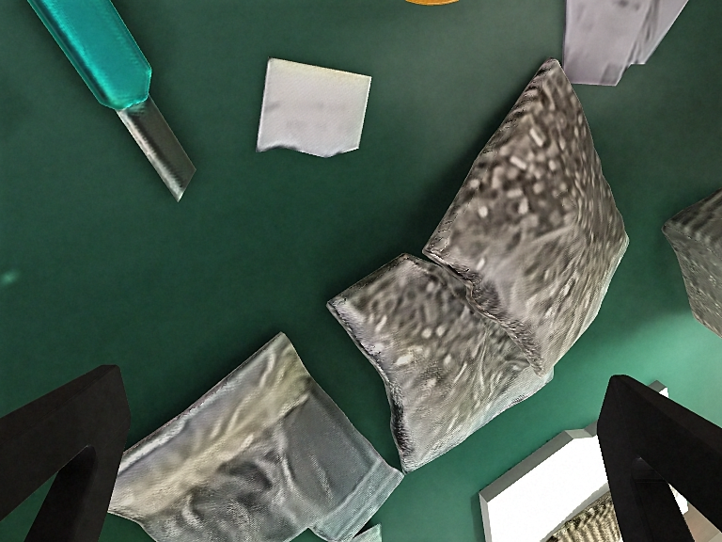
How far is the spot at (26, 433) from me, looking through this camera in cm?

8.2

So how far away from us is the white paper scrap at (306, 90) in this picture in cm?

30.8

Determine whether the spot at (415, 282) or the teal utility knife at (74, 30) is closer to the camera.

teal utility knife at (74, 30)

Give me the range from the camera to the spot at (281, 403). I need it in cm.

38.9

